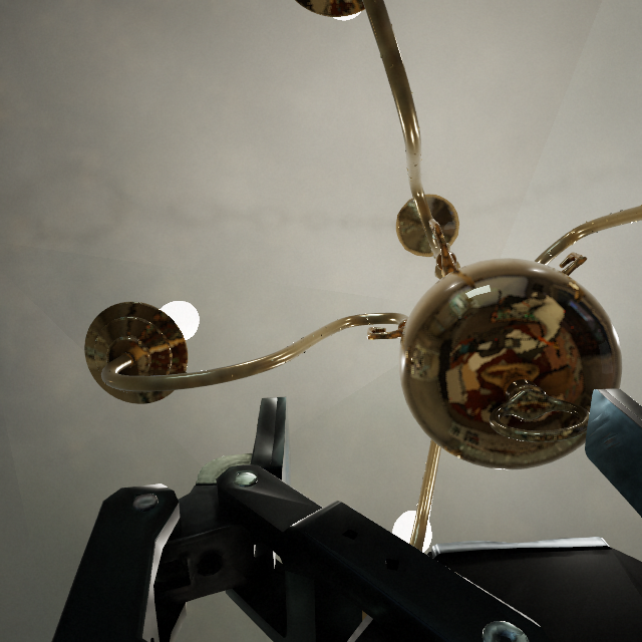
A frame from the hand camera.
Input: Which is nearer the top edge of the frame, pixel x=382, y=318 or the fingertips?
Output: pixel x=382, y=318
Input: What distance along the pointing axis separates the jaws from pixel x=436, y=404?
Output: 0.105 meters
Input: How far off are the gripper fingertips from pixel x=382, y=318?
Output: 0.292 meters
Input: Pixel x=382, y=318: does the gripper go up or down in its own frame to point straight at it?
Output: down
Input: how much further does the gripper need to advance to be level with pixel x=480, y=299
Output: 0.110 meters
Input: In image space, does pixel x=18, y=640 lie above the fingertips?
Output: no
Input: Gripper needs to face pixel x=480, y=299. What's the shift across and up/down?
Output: 0.050 meters to the right; 0.002 meters up
